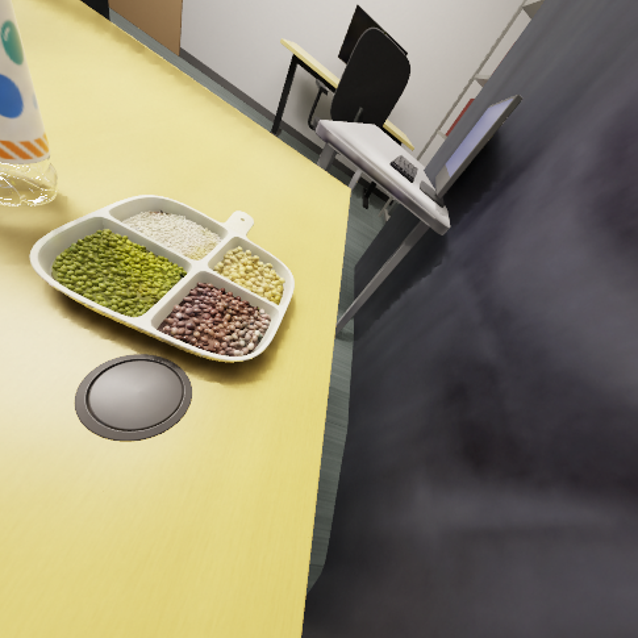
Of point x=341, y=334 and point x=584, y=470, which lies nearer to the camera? point x=584, y=470
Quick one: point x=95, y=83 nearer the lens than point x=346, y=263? yes
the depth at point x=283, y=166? 543mm
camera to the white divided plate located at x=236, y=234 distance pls 280mm
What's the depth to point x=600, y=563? 237mm
